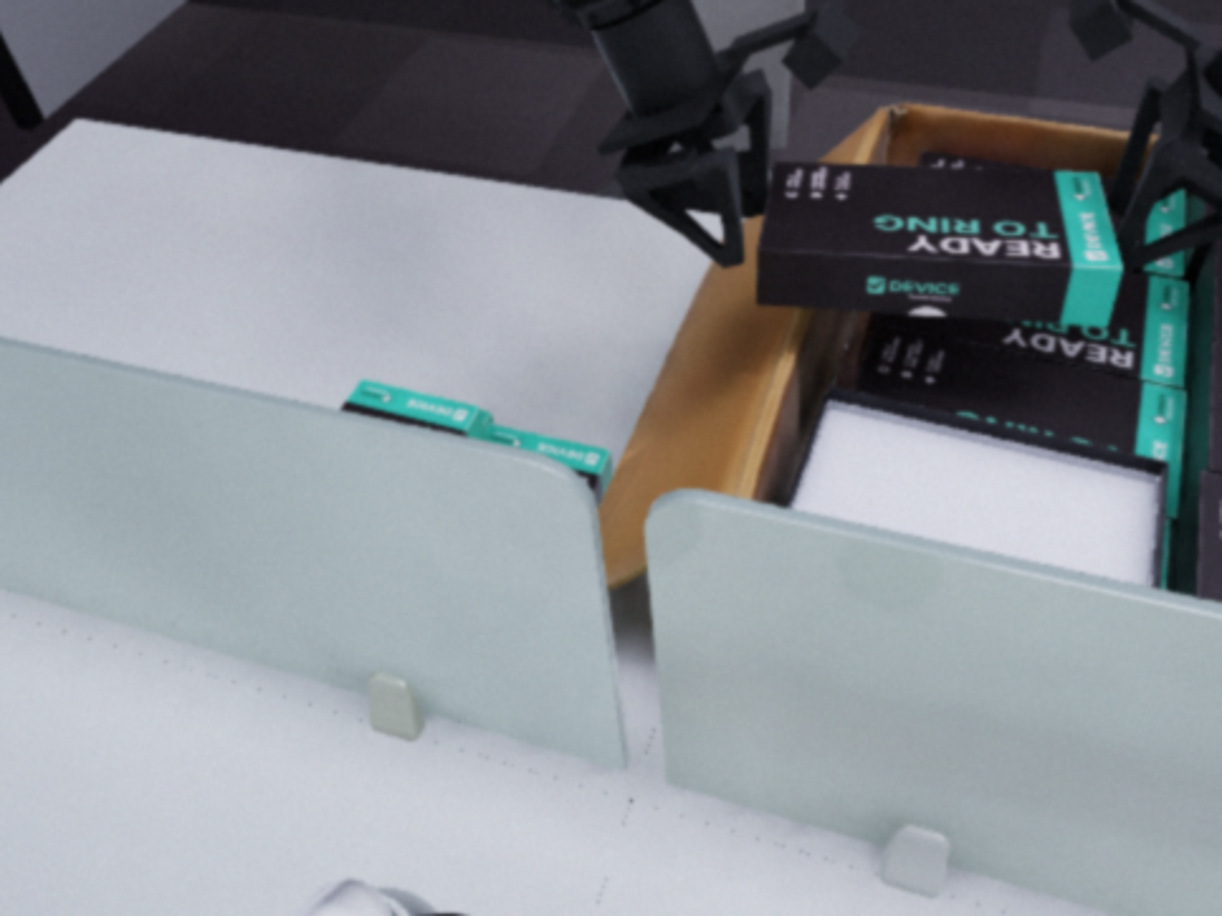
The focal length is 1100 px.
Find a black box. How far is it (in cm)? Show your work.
Pixel: (833, 244)
Opposite edges: (759, 233), (1117, 250)
Apparent size = sqrt((1117 - 759)^2 + (250 - 233)^2) = 358 px
Actual size: about 19.7 cm
Distance = focal length * actual size / apparent size = 1100 * 19.7 / 358 = 60.5 cm
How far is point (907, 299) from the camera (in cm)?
63.1
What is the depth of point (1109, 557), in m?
0.586
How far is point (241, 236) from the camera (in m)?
1.142
